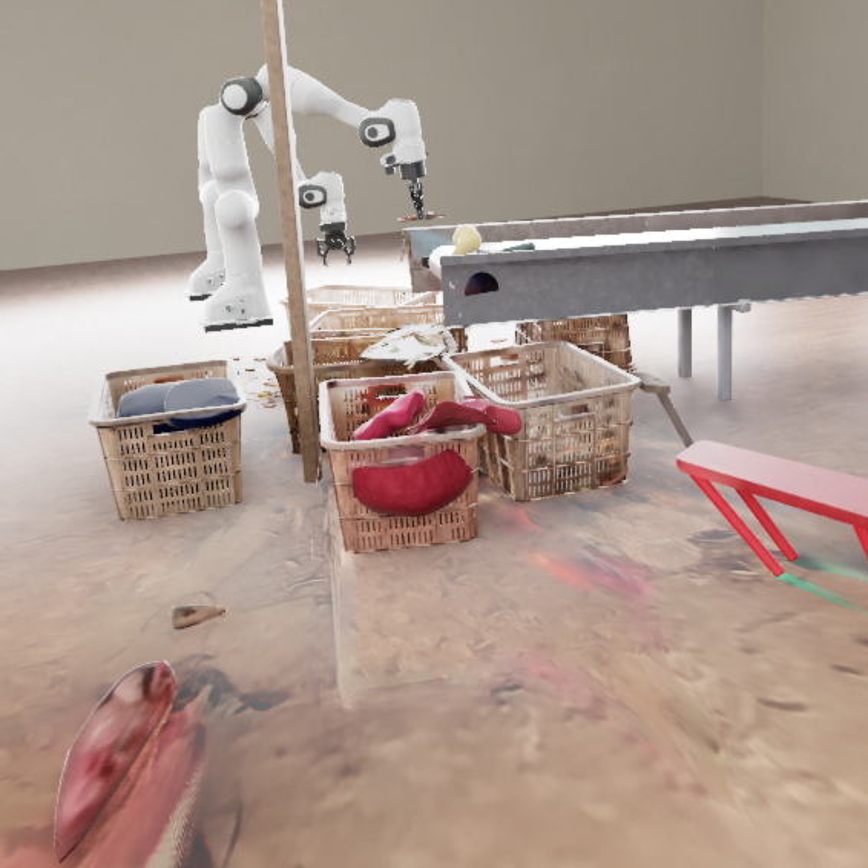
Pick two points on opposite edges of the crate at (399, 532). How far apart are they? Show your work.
Actual size ≈ 32.4 cm
Edges: (330, 467), (478, 456)
Size in pixels = sqrt((478 - 330)^2 + (467 - 456)^2) = 148 px
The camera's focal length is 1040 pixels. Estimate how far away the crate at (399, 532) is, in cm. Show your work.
Depth = focal length * actual size / size in pixels = 1040 * 32.4 / 148 = 227.7 cm
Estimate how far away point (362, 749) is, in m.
1.607
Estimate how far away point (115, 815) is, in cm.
148.4
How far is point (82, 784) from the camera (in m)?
1.496
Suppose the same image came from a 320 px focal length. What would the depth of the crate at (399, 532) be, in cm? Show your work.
Depth = focal length * actual size / size in pixels = 320 * 32.4 / 148 = 70.1 cm
